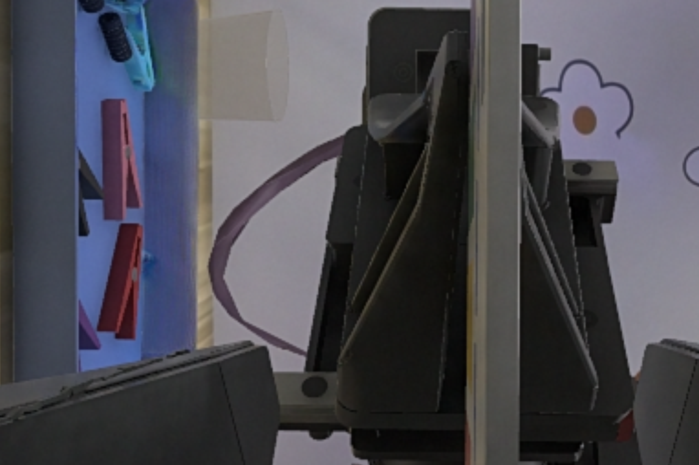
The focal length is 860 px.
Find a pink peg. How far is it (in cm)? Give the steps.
Location: (114, 114)
Edges: (120, 99), (122, 219)
Size in the image = sqrt((122 - 120)^2 + (219 - 99)^2) = 120 px
Real size: about 7.1 cm
Distance from the camera = focal length * real size / size in the image = 860 * 7.1 / 120 = 50.9 cm
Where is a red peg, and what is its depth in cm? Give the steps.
Location: (118, 310)
Edges: (116, 338), (124, 223)
Size in the image = sqrt((124 - 116)^2 + (338 - 223)^2) = 115 px
Real size: about 7.1 cm
Distance from the camera = focal length * real size / size in the image = 860 * 7.1 / 115 = 53.1 cm
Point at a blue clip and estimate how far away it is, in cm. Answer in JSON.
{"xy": [138, 61], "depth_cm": 53.8}
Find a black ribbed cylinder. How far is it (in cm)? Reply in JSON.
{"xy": [107, 24], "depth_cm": 49.8}
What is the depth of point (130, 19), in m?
0.542
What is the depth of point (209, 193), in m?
0.740
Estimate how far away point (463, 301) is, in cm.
19.8
